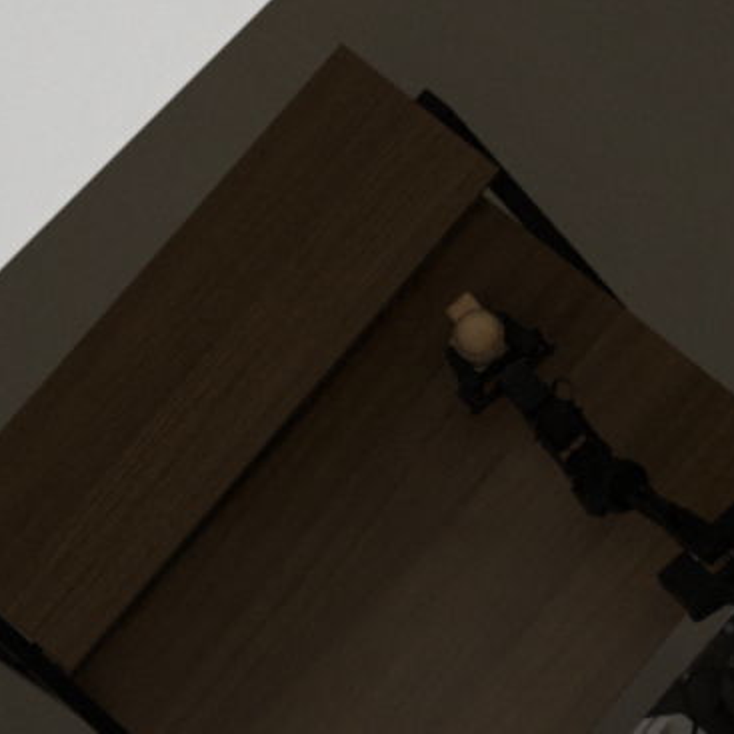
> I need the width of the wooden ball.
A) 0.04 m
B) 0.08 m
C) 0.02 m
A
> How far into the scene is the wooden ball, counting from the camera?
A) 7.17 m
B) 1.64 m
C) 3.43 m
D) 0.78 m
C
